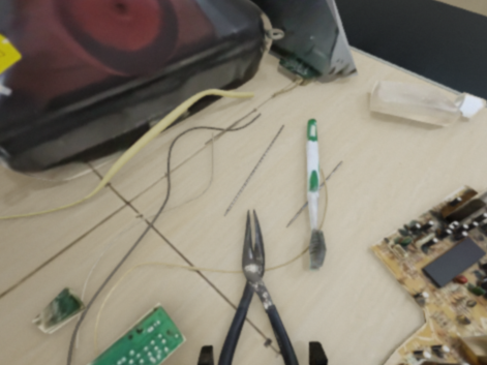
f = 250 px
<question>What's the distance to the small green block located at column 58, row 310 from the camera position? Answer in meters. No need to be exact.</question>
<answer>roughly 0.21 m</answer>
<question>dist the pale yellow cable located at column 249, row 94 to the needle nose pliers located at column 253, row 283? Answer in meters. No need to be exact.</question>
<answer>roughly 0.25 m</answer>
<question>Could you check which is nearer to the camera, the pale yellow cable or the long green circuit board located at column 149, row 342?</question>
<answer>the long green circuit board</answer>
<question>What depth does the camera see the needle nose pliers at? Answer in meters. No need to be exact.</question>
<answer>roughly 0.22 m</answer>
<question>What's the depth to the translucent plastic bottle located at column 438, row 108? Answer in meters. No need to be exact.</question>
<answer>roughly 0.31 m</answer>
